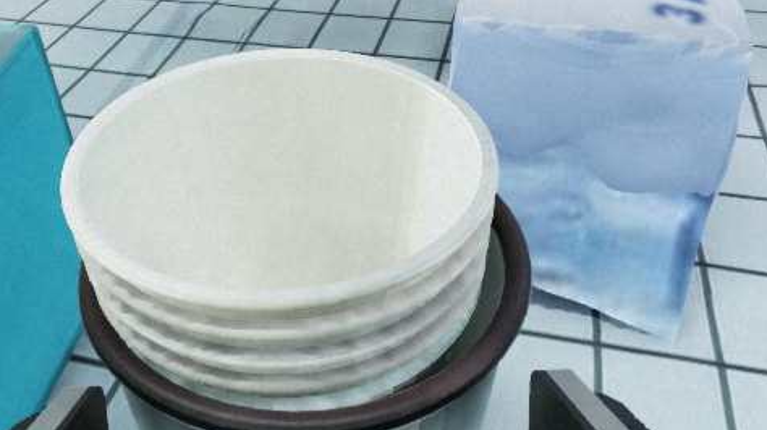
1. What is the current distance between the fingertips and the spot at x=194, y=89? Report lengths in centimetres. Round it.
7 cm
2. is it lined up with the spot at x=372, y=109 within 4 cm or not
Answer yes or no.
no
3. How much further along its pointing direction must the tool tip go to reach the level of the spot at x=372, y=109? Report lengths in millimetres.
11 mm
